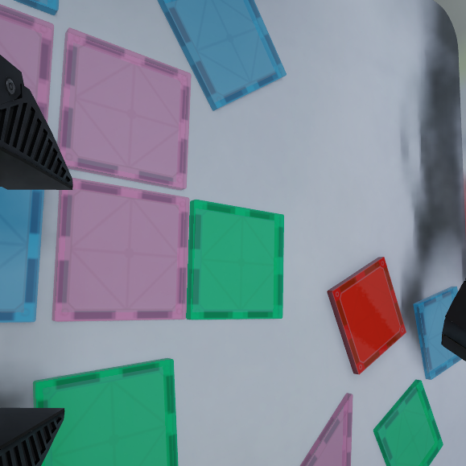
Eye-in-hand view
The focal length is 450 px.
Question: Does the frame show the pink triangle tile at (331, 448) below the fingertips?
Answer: yes

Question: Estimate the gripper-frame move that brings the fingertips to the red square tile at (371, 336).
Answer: right 18.6 centimeters; down 3.5 centimeters; forward 18.5 centimeters

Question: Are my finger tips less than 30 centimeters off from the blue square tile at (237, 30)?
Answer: yes

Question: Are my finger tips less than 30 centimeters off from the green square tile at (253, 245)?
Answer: yes

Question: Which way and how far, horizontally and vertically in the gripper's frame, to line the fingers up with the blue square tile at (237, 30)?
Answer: right 7.6 centimeters; up 18.2 centimeters

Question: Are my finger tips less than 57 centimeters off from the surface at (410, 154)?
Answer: yes

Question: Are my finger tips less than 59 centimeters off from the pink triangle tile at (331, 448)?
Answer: yes

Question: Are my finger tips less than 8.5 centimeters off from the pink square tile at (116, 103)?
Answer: no

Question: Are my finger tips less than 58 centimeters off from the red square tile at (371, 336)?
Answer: yes

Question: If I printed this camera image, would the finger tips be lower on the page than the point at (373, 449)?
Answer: no

